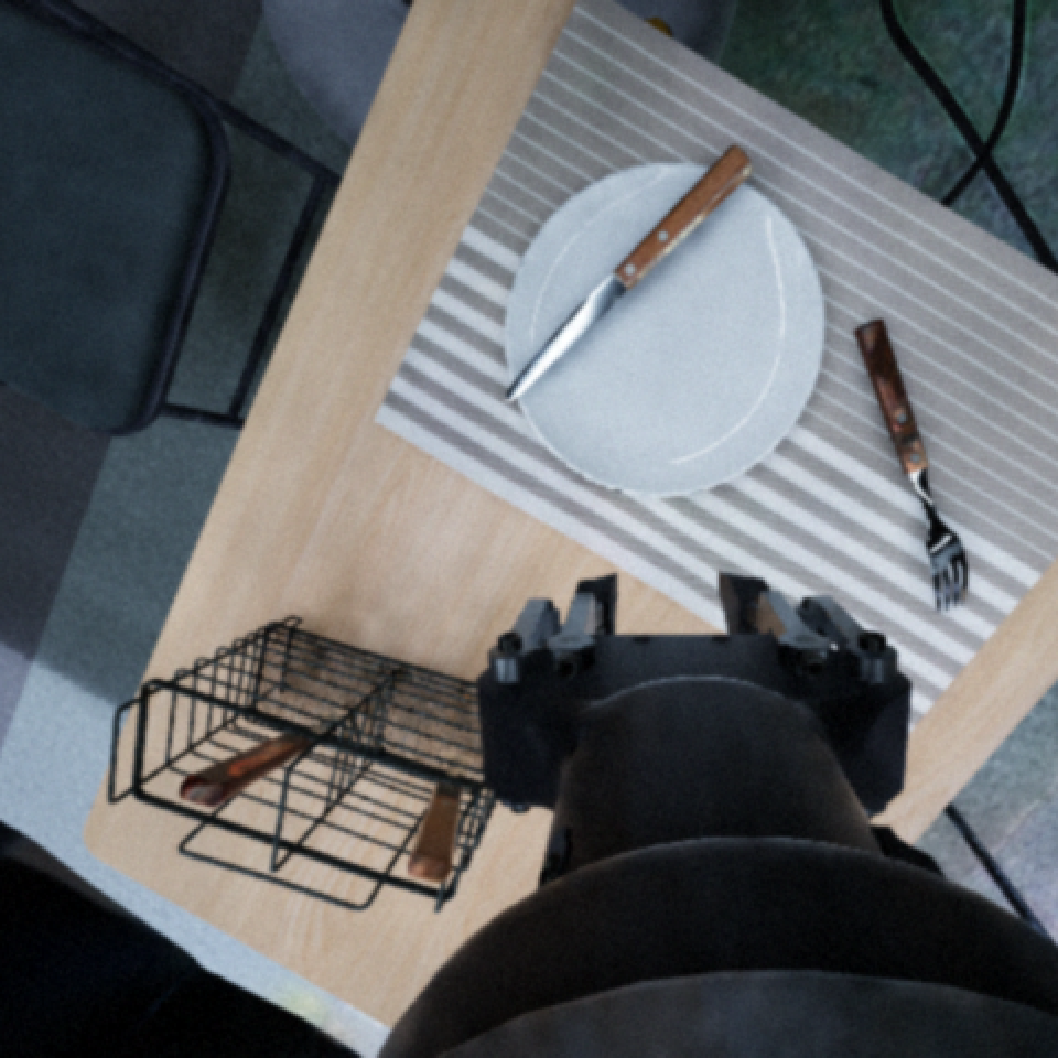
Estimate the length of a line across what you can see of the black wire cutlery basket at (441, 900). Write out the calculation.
Real size ≈ 22.8 cm
Edges: (132, 700), (489, 819)
Size in the image = sqrt((489 - 132)^2 + (819 - 700)^2) = 376 px
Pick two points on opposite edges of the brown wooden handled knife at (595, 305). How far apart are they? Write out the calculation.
Real size ≈ 20.1 cm
Edges: (504, 396), (747, 154)
Size in the image = sqrt((747 - 504)^2 + (396 - 154)^2) = 343 px
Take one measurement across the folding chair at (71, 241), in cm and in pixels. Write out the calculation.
Real size ≈ 40.8 cm
Edges: (21, 391), (138, 44)
Size in the image = sqrt((138 - 21)^2 + (391 - 44)^2) = 366 px
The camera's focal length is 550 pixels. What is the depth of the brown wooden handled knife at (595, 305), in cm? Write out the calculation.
Depth = focal length * real size / size in the image = 550 * 20.1 / 343 = 32.2 cm
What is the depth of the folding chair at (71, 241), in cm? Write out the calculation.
Depth = focal length * real size / size in the image = 550 * 40.8 / 366 = 61.3 cm
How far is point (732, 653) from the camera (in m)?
0.13
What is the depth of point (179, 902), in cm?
51.3
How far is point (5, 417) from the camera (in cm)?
111.8
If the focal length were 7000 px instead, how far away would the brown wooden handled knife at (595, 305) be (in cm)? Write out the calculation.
Depth = focal length * real size / size in the image = 7000 * 20.1 / 343 = 410.2 cm
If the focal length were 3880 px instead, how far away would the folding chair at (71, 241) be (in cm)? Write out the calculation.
Depth = focal length * real size / size in the image = 3880 * 40.8 / 366 = 432.5 cm
